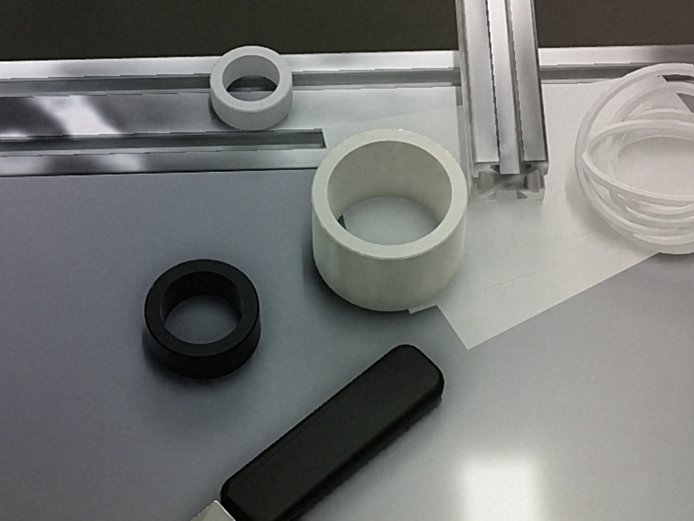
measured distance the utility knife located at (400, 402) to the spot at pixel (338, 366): 34 mm
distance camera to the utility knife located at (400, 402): 738 mm
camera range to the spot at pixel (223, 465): 738 mm
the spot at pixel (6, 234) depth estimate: 791 mm
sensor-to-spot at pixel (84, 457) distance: 740 mm
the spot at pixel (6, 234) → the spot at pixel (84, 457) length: 106 mm
